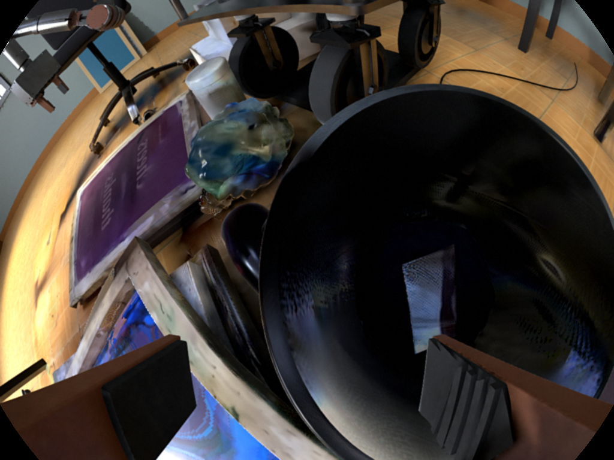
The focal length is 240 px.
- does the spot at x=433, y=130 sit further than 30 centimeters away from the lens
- No.
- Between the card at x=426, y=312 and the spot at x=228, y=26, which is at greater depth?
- The spot at x=228, y=26 is farther.
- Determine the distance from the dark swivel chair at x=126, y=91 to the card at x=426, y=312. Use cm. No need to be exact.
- About 119 centimeters, straight-line.
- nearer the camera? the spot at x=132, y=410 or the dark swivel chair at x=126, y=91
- The spot at x=132, y=410, it seems.
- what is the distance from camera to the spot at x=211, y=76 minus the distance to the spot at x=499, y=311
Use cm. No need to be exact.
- It's 15 centimeters deeper.
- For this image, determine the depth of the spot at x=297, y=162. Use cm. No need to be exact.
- Approximately 13 centimeters.
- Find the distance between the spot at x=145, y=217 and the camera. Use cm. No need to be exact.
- The depth is 46 centimeters.
